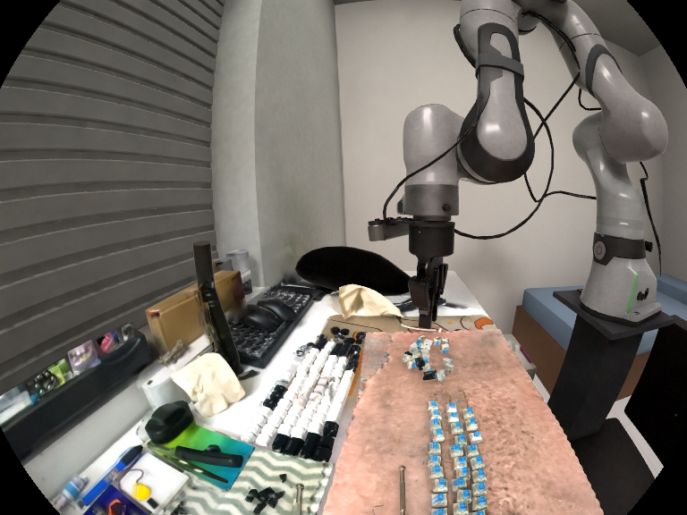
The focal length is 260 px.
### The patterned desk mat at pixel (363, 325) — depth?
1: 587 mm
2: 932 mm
1: 587 mm

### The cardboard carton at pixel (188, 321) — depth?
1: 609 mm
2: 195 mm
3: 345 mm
3: 345 mm

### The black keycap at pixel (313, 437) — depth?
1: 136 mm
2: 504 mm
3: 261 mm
3: 261 mm

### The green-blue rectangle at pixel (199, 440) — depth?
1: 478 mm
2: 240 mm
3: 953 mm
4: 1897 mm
2: 240 mm

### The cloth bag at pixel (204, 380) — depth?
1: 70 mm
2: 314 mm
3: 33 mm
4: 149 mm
2: 314 mm

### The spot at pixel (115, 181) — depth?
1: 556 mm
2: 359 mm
2: 359 mm

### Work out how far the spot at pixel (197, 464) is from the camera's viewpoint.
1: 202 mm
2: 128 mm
1: 202 mm

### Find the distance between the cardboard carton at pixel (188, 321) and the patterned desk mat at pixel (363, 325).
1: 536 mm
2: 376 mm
2: 376 mm

